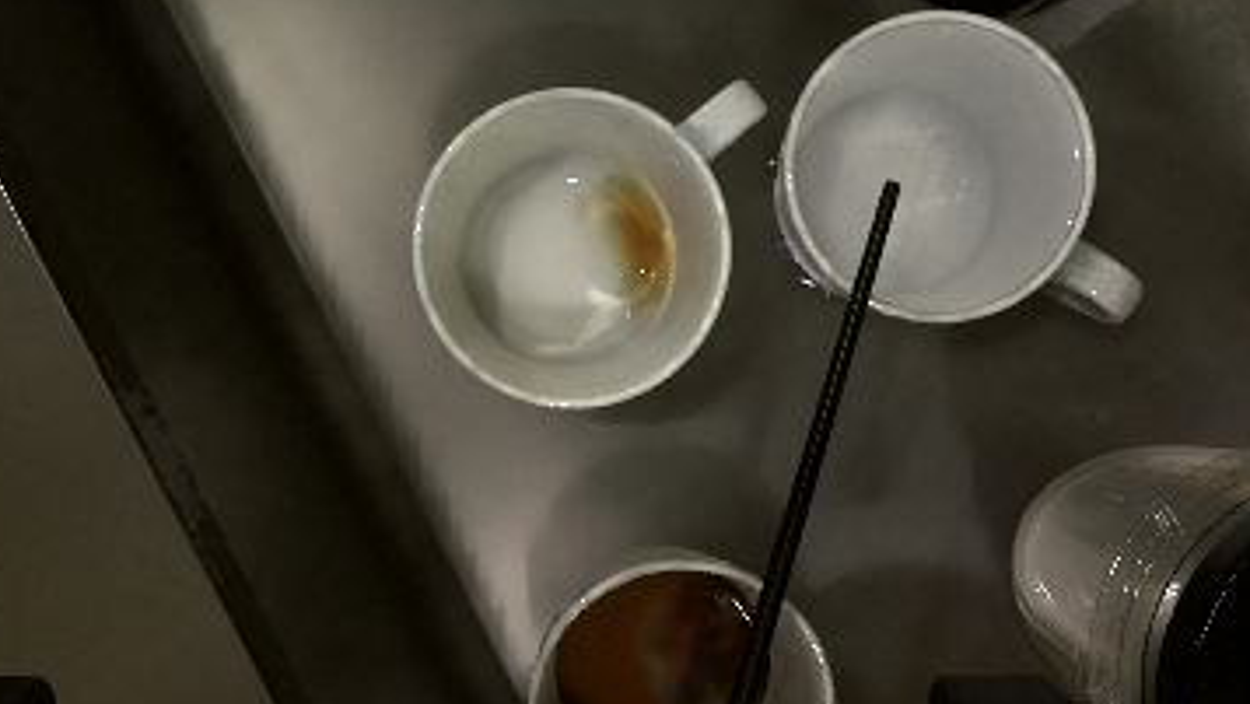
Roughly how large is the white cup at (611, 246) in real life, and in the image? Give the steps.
Real size ≈ 9.0 cm
Endpoints: (413, 254), (731, 242)
Size in the image = √((731 - 413)² + (254 - 242)²) = 318 px
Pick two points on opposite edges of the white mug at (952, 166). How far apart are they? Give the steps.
Real size ≈ 9.2 cm
Endpoints: (771, 166), (1095, 166)
Size in the image = 1095 - 771 = 324 px
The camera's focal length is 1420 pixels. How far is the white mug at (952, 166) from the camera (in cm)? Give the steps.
Distance = focal length · real size / size in the image = 1420 · 9.2 / 324 = 40.3 cm
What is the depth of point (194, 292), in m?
0.398
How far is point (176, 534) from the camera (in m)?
0.293
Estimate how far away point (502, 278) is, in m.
0.464
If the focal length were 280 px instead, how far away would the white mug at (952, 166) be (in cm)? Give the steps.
Distance = focal length · real size / size in the image = 280 · 9.2 / 324 = 8.0 cm
